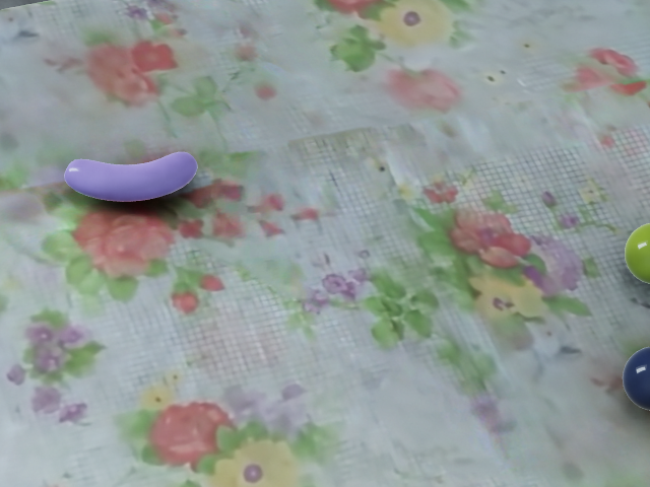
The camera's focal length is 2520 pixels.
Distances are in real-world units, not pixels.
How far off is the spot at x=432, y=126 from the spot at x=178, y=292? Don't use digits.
nineteen centimetres
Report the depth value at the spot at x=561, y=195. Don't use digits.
one hundred thirty-seven centimetres
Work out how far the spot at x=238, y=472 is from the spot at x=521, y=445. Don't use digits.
fourteen centimetres
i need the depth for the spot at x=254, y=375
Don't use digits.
one hundred twenty-five centimetres
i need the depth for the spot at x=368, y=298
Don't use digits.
one hundred thirty centimetres
